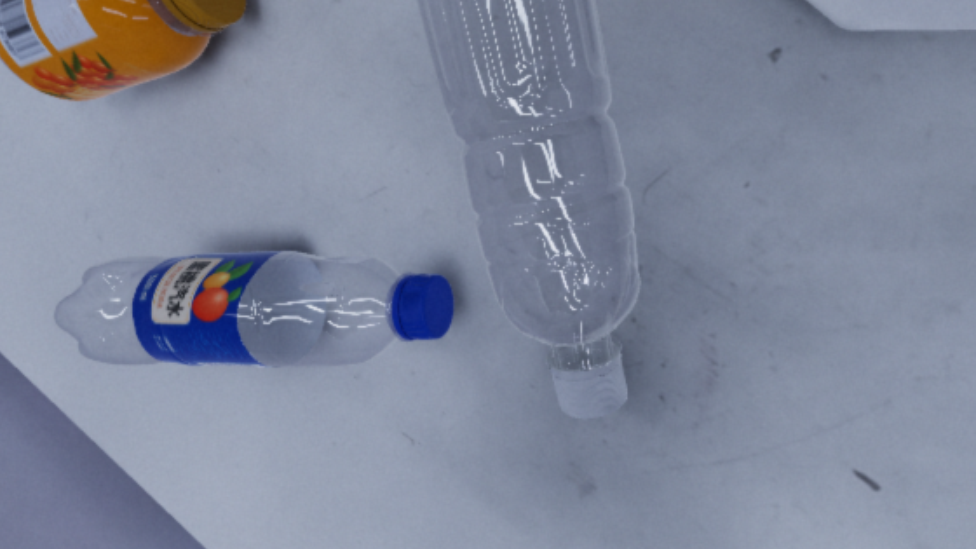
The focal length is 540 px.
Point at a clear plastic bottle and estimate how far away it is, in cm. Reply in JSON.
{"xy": [506, 21], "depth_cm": 17.8}
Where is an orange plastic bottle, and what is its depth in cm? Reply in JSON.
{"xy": [56, 23], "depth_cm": 24.8}
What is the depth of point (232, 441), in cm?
36.2
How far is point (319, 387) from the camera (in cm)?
32.6
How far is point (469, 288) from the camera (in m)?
0.278
